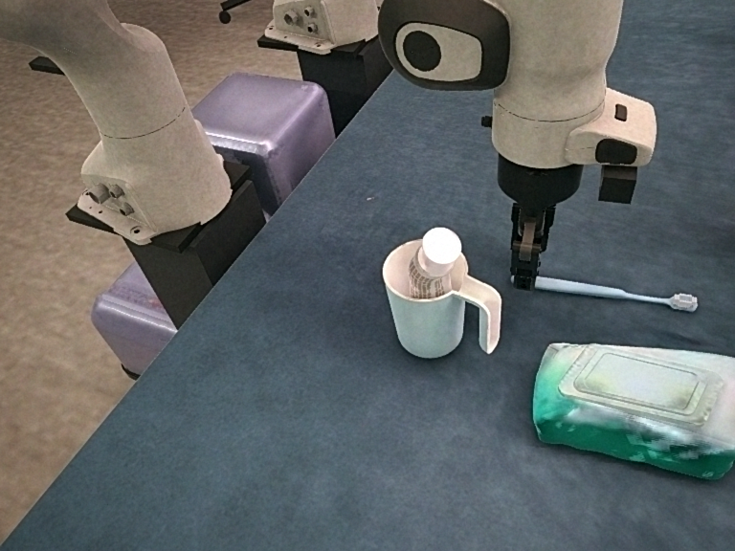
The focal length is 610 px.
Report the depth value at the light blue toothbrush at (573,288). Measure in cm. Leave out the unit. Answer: 64.8
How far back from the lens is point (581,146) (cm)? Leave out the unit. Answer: 48.2
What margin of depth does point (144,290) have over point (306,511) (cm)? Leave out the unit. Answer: 75.8
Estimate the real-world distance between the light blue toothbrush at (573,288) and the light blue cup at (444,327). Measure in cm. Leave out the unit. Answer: 16.7
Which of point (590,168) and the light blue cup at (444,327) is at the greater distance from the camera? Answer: point (590,168)
